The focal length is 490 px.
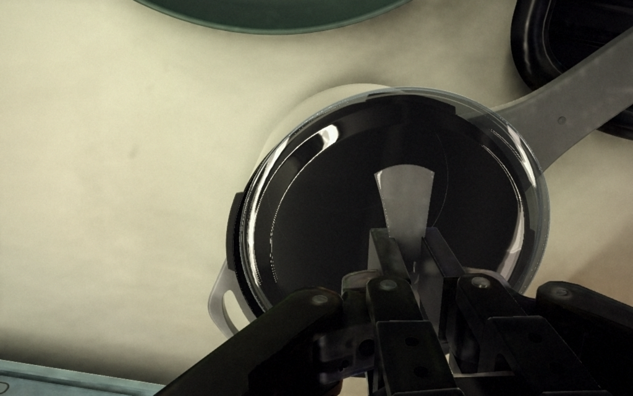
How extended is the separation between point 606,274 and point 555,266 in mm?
32

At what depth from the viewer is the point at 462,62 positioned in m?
0.245

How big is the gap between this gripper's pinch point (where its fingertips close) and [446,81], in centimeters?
11.4

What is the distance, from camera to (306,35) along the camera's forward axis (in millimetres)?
238

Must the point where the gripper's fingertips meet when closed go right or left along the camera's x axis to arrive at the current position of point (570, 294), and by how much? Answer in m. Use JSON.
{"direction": "right", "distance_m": 0.033}

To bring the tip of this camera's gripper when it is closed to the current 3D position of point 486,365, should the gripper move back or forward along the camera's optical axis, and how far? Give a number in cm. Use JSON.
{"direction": "back", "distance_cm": 6.4}

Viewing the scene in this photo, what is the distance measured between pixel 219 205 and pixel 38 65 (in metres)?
0.109

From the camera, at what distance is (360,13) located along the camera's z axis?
0.664 feet

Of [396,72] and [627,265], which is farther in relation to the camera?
[627,265]

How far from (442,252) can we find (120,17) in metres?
0.184

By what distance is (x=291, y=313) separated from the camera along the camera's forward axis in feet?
0.376

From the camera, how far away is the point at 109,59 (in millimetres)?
238

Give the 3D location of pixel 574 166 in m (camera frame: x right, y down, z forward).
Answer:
(0.138, -0.017, 0.265)

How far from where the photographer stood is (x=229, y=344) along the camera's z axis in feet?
0.341

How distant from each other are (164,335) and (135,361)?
1.03 inches

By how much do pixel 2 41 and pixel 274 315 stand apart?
209 millimetres

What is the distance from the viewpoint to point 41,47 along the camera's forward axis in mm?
235

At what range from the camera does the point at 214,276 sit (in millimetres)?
279

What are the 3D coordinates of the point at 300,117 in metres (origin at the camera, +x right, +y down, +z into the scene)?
(-0.006, -0.031, 0.192)

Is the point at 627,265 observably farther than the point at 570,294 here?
Yes

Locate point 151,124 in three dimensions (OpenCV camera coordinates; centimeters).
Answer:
(-8.3, -3.7, 24.9)

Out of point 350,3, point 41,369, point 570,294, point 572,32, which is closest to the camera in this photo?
point 570,294

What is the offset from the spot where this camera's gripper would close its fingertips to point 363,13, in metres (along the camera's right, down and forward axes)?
(-0.010, -0.095, 0.030)

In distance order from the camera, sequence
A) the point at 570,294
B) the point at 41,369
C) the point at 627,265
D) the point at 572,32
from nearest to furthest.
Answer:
1. the point at 570,294
2. the point at 572,32
3. the point at 41,369
4. the point at 627,265

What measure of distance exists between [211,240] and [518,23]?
0.184m

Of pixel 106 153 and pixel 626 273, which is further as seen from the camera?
pixel 626 273

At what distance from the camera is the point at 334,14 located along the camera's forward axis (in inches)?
8.15
